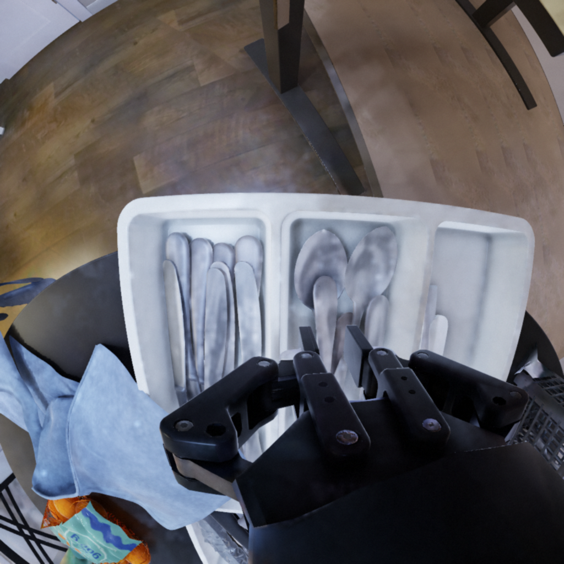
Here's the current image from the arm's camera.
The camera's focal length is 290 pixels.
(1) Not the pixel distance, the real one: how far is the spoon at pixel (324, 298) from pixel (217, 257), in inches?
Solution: They're about 3.2 in apart.
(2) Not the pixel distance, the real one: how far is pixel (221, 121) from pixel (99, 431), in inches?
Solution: They're about 36.9 in apart.
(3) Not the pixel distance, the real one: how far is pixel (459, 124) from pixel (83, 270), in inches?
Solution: They're about 46.4 in apart.
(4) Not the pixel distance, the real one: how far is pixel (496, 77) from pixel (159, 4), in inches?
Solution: They're about 56.9 in apart.
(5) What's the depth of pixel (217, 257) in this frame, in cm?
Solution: Pixel (217, 257) sits about 19.8 cm away.
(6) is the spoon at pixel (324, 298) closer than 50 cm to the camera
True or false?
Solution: true
